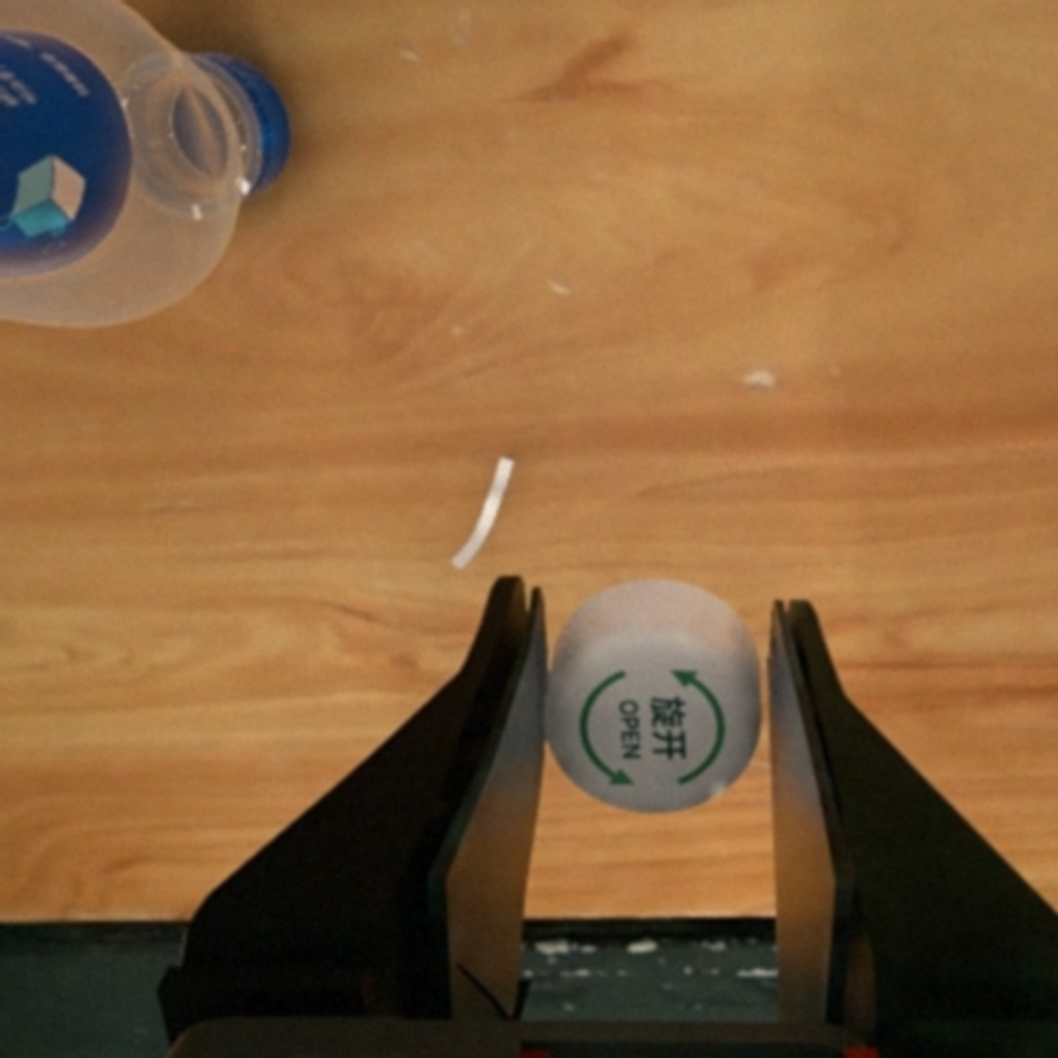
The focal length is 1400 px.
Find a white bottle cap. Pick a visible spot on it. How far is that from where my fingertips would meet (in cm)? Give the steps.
Where the fingertips would meet: pixel (656, 697), depth: about 20.1 cm
White bottle cap: pixel (646, 673), depth: about 18.6 cm
Forward = object depth - fingertip depth = 18.6 - 20.1 = -1.5 cm
Right of the fingertips: about -0.1 cm
Down from the fingertips: about -0.5 cm
Distance = sqrt(forward^2 + right^2 + down^2) = sqrt((-1.5)^2 + (-0.1)^2 + (-0.5)^2) = 1.6 cm
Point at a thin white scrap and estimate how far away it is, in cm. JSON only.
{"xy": [486, 519], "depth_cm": 31.8}
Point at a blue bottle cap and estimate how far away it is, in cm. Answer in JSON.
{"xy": [267, 98], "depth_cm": 28.4}
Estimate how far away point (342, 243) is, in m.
0.30
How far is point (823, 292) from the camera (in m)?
0.29
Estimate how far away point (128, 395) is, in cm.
32.3
